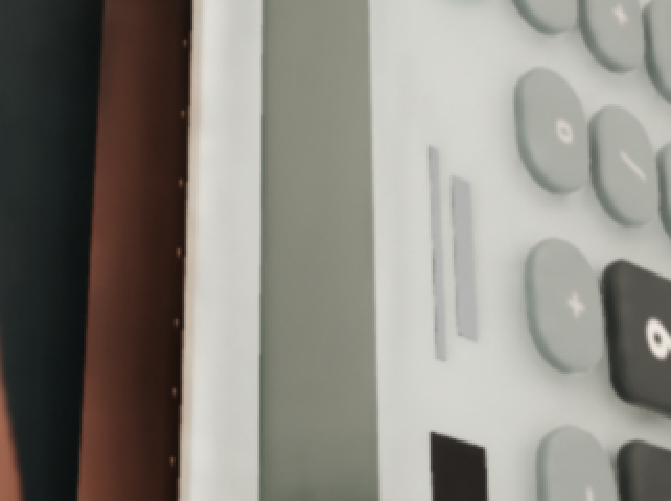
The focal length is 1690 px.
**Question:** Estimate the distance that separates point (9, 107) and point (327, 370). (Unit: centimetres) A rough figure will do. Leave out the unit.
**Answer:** 5

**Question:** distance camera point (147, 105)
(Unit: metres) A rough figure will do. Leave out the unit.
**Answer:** 0.16

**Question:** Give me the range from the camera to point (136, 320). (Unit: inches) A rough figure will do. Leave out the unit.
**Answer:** 6

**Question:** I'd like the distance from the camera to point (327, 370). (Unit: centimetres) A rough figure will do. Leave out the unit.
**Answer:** 15

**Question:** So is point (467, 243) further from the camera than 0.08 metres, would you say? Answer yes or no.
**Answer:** Yes.

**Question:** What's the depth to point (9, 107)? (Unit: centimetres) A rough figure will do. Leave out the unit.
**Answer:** 18

